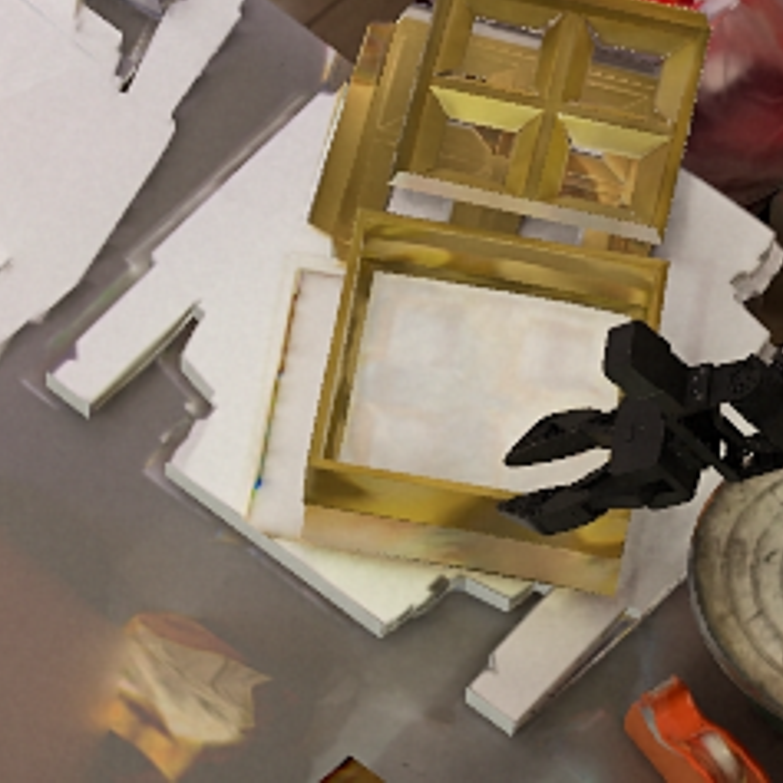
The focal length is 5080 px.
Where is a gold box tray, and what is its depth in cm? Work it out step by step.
Location: (579, 576)
Edges: (304, 525), (620, 570)
Size in the image = √((620 − 304)² + (570 − 525)²) = 319 px
Real size ≈ 25.8 cm
Depth = focal length × real size ÷ size in the image = 5080 × 25.8 ÷ 319 = 410.9 cm
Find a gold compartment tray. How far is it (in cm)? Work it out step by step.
Location: (629, 133)
Edges: (417, 70), (689, 130)
Size in the image = √((689 − 417)² + (130 − 70)²) = 279 px
Real size ≈ 24.1 cm
Depth = focal length × real size ÷ size in the image = 5080 × 24.1 ÷ 279 = 438.8 cm
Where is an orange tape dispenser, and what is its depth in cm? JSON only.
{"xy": [685, 751], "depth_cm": 403.4}
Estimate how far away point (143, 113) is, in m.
4.472
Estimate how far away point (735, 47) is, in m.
4.760
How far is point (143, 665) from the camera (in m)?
4.146
